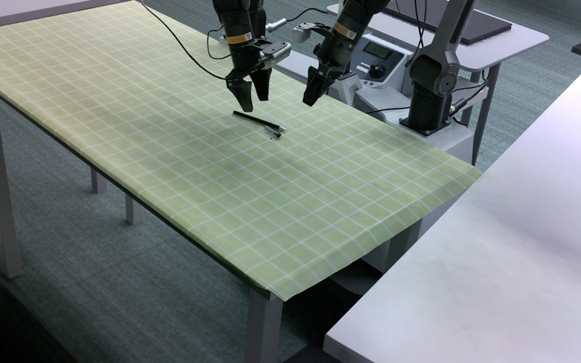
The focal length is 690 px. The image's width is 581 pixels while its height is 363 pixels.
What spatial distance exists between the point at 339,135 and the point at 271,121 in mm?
156

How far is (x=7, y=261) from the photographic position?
2.08 m

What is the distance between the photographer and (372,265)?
2008mm

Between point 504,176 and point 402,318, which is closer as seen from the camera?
point 402,318

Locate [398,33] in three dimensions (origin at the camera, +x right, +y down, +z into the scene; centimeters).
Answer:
(29.4, -40.3, 189.4)

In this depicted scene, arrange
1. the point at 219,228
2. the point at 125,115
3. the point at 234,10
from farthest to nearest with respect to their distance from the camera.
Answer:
the point at 125,115, the point at 234,10, the point at 219,228

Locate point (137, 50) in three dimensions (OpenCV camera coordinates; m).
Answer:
(-0.395, -0.338, 1.789)

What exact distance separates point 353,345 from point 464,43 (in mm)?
1130

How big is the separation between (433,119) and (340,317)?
712 millimetres

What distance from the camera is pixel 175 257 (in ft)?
7.45

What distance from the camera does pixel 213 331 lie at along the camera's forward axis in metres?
2.01

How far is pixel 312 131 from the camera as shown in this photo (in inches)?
59.62

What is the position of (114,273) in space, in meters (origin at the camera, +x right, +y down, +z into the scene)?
(-0.553, 0.289, 2.180)

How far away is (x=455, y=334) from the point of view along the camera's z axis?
103.1cm

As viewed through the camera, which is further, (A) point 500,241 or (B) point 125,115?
(B) point 125,115

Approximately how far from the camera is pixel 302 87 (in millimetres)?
1691

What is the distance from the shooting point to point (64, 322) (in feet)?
6.52

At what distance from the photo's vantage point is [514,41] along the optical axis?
192.6cm

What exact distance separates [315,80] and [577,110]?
786 millimetres

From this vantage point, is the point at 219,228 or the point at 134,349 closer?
the point at 219,228

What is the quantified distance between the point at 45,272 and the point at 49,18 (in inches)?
30.53

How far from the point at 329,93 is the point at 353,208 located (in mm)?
584

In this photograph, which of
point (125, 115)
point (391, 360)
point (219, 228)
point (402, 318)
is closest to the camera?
point (391, 360)
